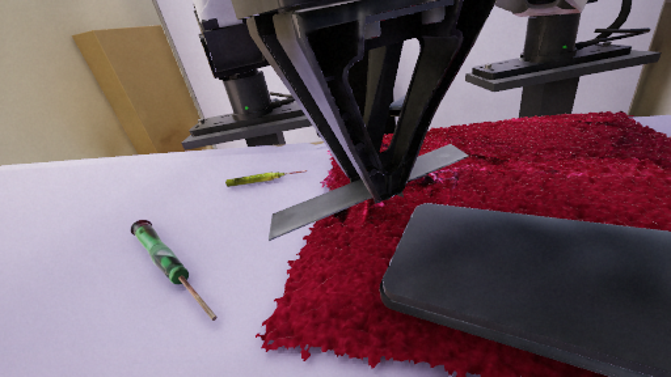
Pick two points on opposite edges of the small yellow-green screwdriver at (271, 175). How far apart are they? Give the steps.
Real span ≈ 8.2 cm
Edges: (225, 183), (306, 170)
Span in the image = √((306 − 225)² + (183 − 170)²) = 82 px
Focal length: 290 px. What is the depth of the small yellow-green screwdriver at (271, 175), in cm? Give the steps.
Depth = focal length × real span ÷ span in the image = 290 × 8.2 ÷ 82 = 29.0 cm
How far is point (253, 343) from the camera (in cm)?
13.8
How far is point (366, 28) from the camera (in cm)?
7.2
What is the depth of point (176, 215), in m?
0.262
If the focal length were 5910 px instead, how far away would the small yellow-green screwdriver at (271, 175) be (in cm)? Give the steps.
Depth = focal length × real span ÷ span in the image = 5910 × 8.2 ÷ 82 = 591.0 cm
